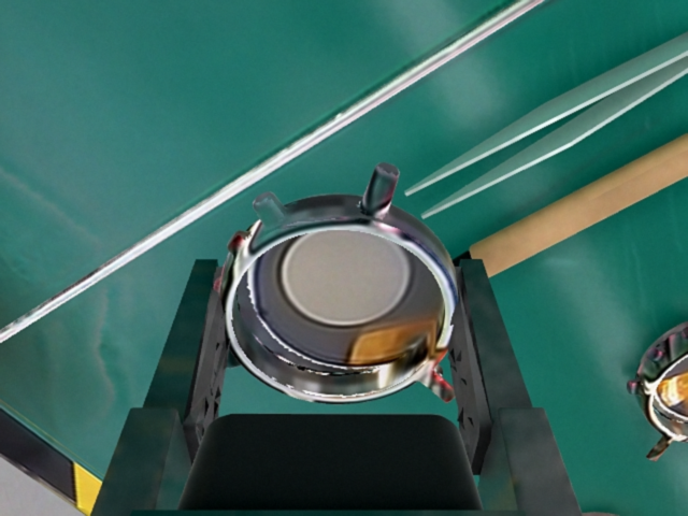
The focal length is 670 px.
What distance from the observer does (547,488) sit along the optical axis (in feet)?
0.303

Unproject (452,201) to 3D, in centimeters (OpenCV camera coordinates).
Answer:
(2.7, -1.4, 17.0)

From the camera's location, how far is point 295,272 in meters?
0.133

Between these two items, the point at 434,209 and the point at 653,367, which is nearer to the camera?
the point at 434,209

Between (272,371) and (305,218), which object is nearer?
(305,218)

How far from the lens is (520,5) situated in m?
0.145

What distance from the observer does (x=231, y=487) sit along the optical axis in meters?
0.051

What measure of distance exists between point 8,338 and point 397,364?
0.412 feet

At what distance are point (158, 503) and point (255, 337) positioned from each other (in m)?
0.053

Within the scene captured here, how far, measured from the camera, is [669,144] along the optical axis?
0.534 feet

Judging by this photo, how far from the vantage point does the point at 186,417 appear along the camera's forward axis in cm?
10.8

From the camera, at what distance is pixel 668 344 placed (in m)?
0.197

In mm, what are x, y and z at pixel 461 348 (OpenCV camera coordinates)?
(21, 16, 121)

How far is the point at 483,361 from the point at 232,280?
4.8cm

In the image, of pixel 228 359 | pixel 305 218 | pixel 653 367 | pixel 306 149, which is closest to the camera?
pixel 305 218

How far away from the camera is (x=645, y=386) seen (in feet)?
0.660

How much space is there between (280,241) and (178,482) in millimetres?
44
